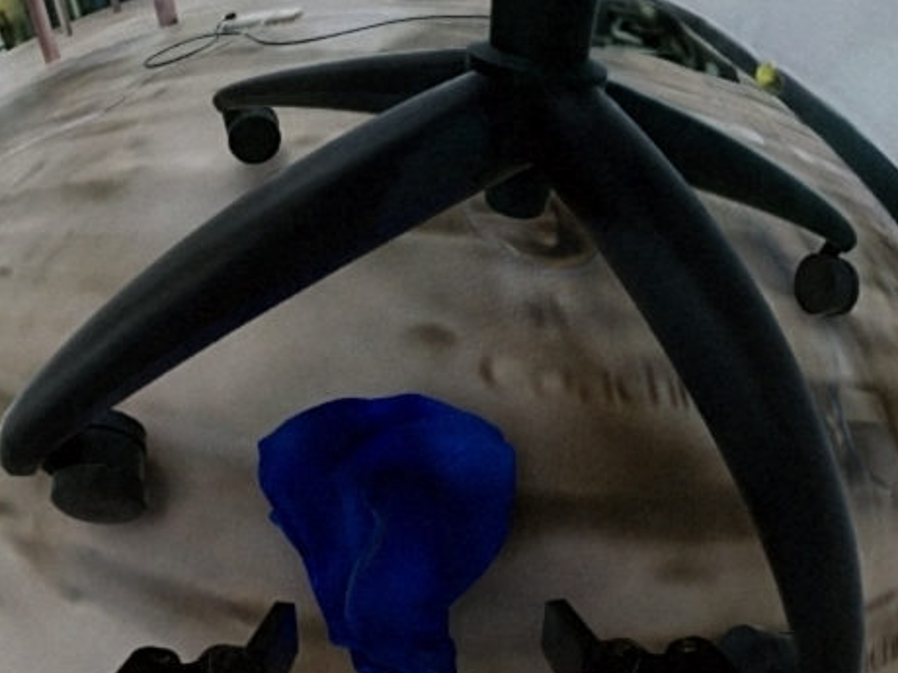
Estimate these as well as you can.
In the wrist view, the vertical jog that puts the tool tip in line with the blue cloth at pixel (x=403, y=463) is 50 mm up.
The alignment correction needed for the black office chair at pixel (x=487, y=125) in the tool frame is 31 mm right and 201 mm up.
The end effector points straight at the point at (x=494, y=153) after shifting 36 mm right and 192 mm up.
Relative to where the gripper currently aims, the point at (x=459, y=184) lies 19 mm right and 177 mm up.
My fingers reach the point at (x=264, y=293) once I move 63 mm left, 122 mm up and 20 mm forward.
